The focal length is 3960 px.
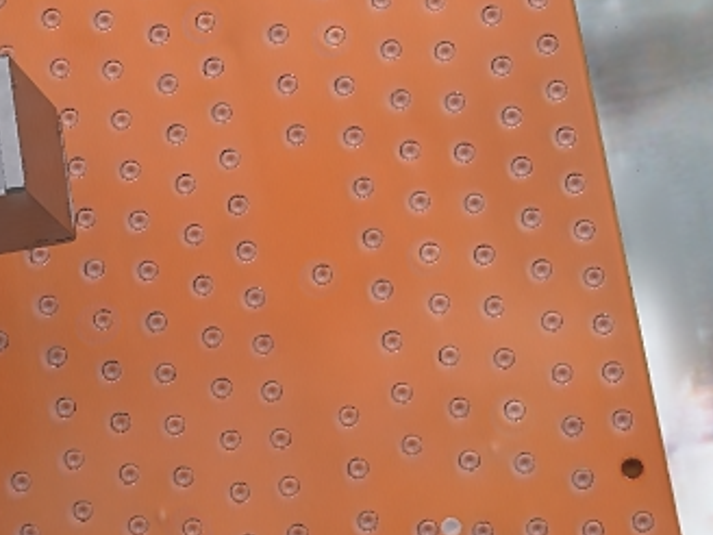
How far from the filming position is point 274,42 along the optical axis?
1.423m

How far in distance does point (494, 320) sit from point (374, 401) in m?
0.051

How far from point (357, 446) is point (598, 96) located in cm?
23.9

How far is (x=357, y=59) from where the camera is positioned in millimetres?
1417

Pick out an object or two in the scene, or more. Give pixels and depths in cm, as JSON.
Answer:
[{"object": "orange perforated plate", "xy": [309, 164], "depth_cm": 141.3}]

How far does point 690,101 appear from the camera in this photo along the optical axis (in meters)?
1.563

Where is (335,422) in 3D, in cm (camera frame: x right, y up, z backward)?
(-0.7, -5.5, -139.5)

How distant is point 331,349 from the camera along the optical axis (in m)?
1.400

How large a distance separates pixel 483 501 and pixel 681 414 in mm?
180

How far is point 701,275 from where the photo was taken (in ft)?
5.088

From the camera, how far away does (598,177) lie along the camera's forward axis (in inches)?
55.04

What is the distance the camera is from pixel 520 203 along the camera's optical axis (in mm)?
1400

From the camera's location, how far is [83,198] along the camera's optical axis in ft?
4.663

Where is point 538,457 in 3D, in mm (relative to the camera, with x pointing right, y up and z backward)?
(63, -66, -1383)
